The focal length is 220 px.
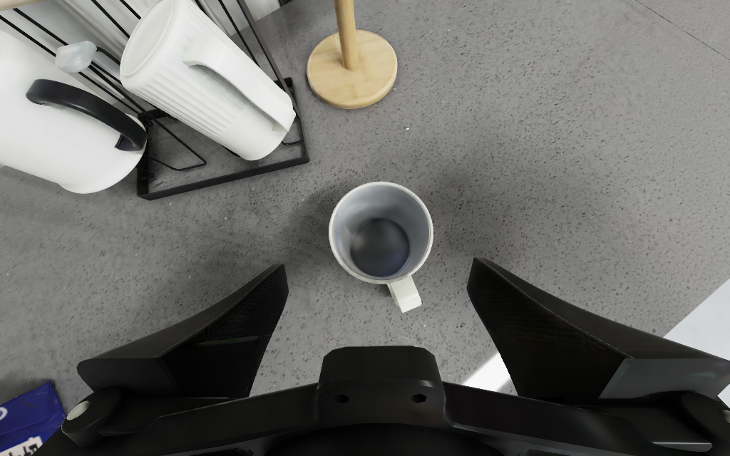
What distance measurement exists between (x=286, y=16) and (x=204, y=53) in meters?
0.33

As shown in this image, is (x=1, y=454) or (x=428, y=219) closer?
(x=428, y=219)

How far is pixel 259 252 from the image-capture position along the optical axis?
0.27m

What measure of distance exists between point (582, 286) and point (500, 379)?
0.14 metres

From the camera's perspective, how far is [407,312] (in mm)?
249

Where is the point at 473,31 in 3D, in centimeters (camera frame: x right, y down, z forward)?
(16.2, -29.4, 33.3)

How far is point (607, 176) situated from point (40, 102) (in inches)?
21.16

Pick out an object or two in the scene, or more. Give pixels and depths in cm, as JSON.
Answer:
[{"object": "black wire cup rack", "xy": [80, 57], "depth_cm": 14.4}, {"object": "wooden mug tree", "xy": [363, 63], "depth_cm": 31.4}, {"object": "white ribbed mug", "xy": [179, 39], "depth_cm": 13.7}]

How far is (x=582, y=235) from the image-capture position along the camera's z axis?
258 mm

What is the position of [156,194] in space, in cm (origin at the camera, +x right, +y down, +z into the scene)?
(-27.0, -4.3, 28.8)

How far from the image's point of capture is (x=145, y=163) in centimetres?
30.6

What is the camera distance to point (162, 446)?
0.04 metres

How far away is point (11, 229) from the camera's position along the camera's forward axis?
0.983ft

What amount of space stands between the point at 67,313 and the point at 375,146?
0.43 m

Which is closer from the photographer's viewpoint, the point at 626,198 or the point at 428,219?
the point at 428,219

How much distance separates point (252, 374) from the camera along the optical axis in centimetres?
9.1

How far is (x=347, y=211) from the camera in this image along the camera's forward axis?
0.663 ft
